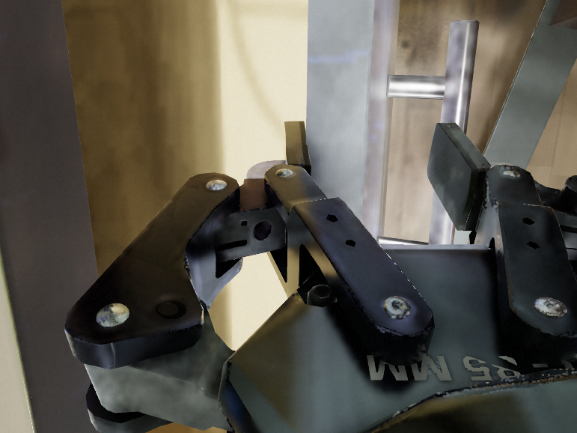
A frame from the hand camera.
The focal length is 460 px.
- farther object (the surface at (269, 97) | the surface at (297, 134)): the surface at (269, 97)
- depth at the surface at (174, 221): 10 centimetres
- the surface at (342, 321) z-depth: 8 centimetres
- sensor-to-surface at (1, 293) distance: 13 centimetres
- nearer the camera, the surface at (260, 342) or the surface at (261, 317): the surface at (260, 342)
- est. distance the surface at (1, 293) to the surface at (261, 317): 20 centimetres
